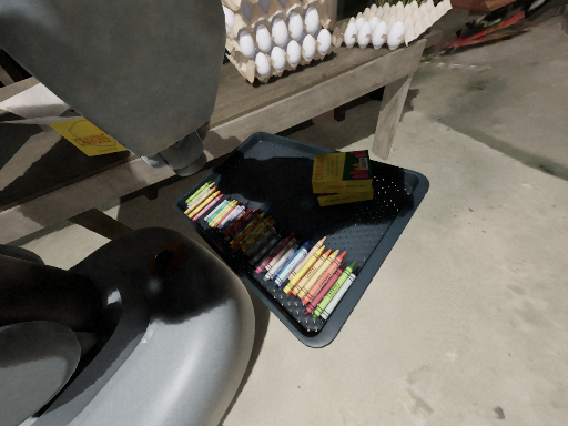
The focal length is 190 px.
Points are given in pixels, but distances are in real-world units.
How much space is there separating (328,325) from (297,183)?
0.265 m

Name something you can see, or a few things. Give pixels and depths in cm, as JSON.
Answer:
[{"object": "plastic tray", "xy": [417, 185], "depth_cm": 28.9}, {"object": "egg tray", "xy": [259, 12], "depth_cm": 46.0}, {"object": "white eggs", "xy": [393, 42], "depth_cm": 52.0}, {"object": "crayon pack", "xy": [345, 164], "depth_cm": 30.4}]

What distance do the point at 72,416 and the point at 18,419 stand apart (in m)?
0.104

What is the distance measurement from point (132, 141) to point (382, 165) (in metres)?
0.350

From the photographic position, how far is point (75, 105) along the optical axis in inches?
3.42

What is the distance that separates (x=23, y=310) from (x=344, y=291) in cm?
42.8

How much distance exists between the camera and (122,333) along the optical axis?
1.071 ft

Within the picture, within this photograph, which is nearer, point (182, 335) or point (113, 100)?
point (113, 100)

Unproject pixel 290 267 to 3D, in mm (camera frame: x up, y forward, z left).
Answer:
(-82, 277, -9)

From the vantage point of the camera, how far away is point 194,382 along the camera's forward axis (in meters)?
0.326

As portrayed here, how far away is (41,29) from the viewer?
2.45 inches

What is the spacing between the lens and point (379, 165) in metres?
0.336

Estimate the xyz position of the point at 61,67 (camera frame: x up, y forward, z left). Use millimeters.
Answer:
(57, 72, 86)

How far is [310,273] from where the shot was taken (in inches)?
10.38

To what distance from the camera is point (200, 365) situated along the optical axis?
337mm

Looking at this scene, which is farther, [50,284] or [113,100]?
[50,284]

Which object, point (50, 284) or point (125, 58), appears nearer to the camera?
point (125, 58)

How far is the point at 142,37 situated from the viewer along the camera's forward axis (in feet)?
0.243
